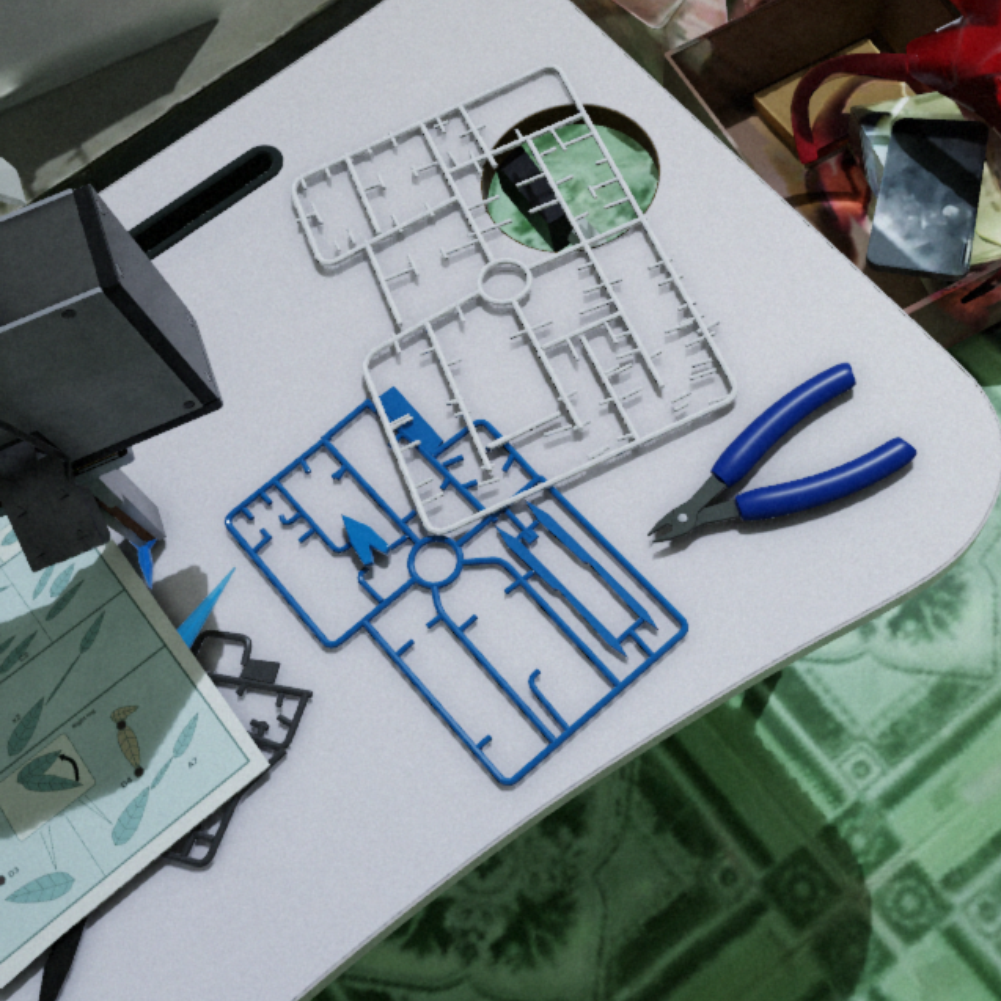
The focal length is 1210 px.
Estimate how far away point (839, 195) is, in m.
0.902
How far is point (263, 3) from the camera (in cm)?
70.4
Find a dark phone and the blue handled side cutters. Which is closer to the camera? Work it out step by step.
Dark phone: at (902, 241), depth: about 82.5 cm
Blue handled side cutters: at (780, 410), depth: about 52.5 cm
Comparison: 52.5 < 82.5
Closer to the camera: blue handled side cutters
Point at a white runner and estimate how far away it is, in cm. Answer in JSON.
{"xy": [714, 349], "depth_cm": 54.5}
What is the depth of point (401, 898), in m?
0.478
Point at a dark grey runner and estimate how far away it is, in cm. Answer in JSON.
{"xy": [263, 679], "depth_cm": 51.4}
